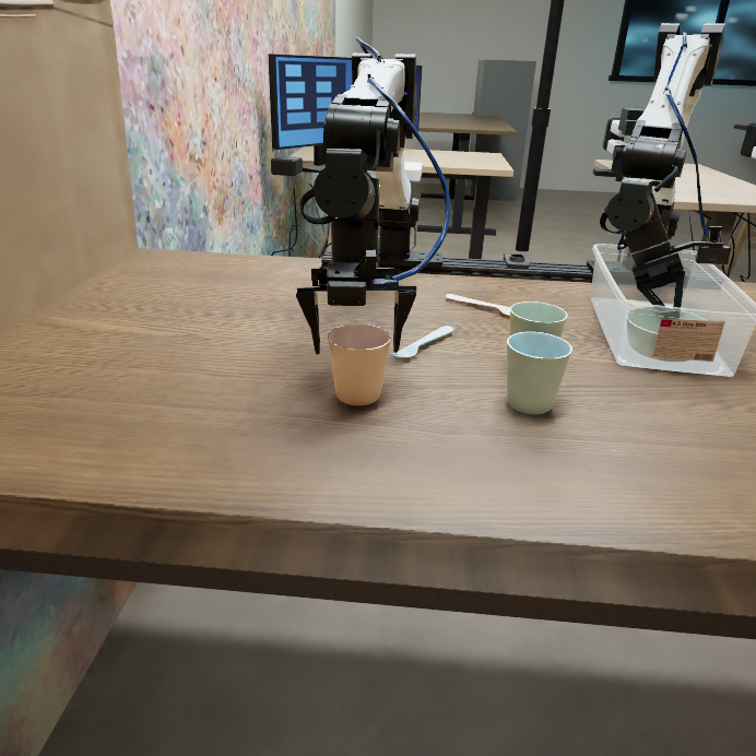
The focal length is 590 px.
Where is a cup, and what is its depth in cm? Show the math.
Pixel: (541, 359)
Edge pixels: (539, 332), (539, 414)
Size in the image = 414 - 332 = 82 px
Actual size ≈ 10.3 cm
Distance from the camera = focal length × actual size / size in the image = 590 × 10.3 / 82 = 74.1 cm
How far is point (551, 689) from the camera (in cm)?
122.1
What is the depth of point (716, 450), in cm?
67.2
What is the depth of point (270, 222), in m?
2.444
